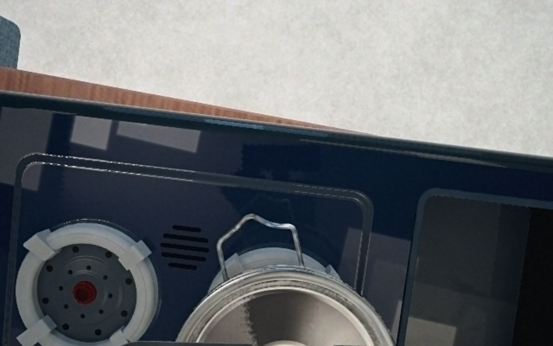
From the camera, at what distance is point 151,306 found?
7.54 inches

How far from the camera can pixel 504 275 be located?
229mm

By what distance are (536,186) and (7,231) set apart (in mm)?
307

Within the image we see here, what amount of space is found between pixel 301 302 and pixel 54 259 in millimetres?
147

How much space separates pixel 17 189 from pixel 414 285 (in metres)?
0.25

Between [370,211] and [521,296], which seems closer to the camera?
[370,211]

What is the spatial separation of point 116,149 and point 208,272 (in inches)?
3.50

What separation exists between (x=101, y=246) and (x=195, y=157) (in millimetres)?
74

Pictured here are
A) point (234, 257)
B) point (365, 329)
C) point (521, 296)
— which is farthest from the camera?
point (521, 296)

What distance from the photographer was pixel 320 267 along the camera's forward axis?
19.0 cm

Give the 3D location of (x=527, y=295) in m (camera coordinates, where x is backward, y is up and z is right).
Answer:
(-0.223, -0.080, 0.165)

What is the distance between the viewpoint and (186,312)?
19.8 cm

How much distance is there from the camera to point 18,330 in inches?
7.84

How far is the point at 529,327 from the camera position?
219 millimetres

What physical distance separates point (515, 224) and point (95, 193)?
0.27 m

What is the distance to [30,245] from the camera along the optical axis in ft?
0.61

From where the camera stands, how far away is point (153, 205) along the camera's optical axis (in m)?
0.19

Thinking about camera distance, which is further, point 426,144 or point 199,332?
point 426,144

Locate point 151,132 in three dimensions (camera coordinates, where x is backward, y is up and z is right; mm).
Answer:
(-194, 23, -71)

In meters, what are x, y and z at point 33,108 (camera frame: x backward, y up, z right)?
(-0.194, 0.037, -0.139)

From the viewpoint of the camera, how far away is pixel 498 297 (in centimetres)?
23.0

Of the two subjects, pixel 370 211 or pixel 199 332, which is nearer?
pixel 199 332

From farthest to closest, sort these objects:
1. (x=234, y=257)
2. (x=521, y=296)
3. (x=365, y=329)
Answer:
(x=521, y=296), (x=234, y=257), (x=365, y=329)
